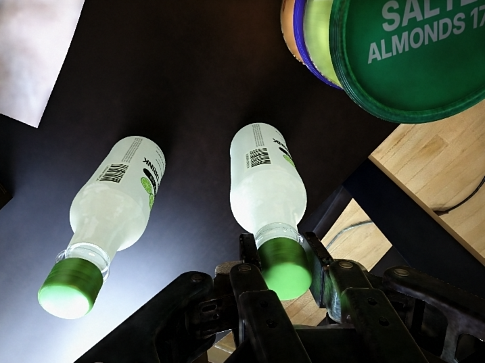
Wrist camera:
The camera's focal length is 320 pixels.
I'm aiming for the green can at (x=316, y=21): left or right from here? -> right
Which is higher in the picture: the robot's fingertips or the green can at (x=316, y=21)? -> the green can at (x=316, y=21)
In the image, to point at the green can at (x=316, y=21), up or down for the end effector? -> up
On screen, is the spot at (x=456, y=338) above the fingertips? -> no
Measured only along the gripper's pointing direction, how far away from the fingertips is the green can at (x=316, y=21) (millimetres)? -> 18
